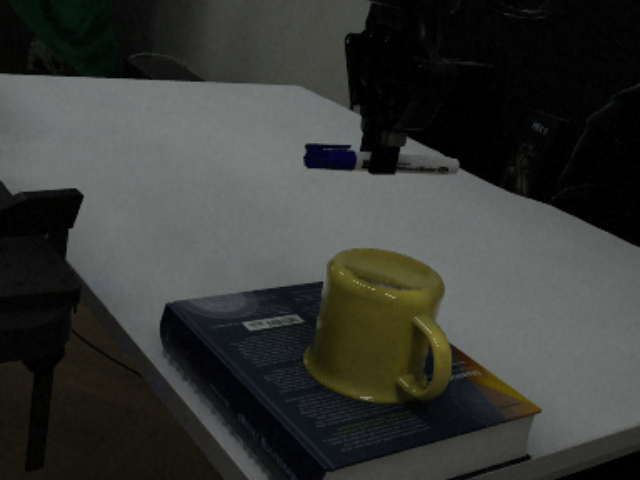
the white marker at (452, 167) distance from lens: 69 cm
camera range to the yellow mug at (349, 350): 62 cm
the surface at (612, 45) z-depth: 162 cm
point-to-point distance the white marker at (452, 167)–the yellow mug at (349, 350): 18 cm
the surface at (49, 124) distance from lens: 128 cm
